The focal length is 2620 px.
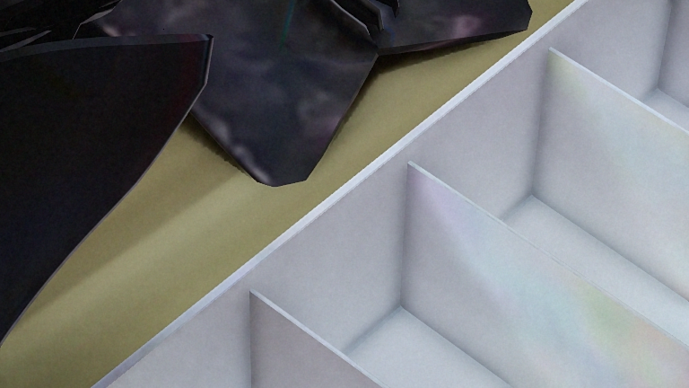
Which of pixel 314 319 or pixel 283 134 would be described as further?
pixel 283 134

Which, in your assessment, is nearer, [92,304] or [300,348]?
[300,348]

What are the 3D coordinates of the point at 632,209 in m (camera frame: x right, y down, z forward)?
(0.083, 0.005, 0.758)

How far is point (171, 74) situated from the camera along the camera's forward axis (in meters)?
0.533

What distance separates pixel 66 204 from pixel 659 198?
0.816 ft

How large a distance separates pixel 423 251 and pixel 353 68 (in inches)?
3.80

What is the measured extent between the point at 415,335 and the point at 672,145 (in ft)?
0.304

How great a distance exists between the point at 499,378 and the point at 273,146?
108mm

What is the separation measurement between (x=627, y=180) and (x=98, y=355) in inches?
6.28

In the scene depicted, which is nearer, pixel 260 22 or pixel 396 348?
pixel 396 348

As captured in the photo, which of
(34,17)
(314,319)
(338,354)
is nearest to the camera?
(34,17)

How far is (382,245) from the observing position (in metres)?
0.730

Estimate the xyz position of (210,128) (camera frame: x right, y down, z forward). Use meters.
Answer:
(-0.041, -0.020, 0.796)

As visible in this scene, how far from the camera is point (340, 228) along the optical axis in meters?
0.703

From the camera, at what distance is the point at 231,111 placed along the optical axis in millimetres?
798

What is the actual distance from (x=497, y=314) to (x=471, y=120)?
5.4 cm

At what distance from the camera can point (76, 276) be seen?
2.525 ft

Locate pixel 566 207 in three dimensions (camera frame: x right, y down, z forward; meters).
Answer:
(0.066, 0.004, 0.781)

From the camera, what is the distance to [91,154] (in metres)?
0.542

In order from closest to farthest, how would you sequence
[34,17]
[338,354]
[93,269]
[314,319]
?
1. [34,17]
2. [338,354]
3. [314,319]
4. [93,269]

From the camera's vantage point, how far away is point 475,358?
0.747 m

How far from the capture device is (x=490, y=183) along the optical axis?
763mm

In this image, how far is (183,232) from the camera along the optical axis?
0.782 meters
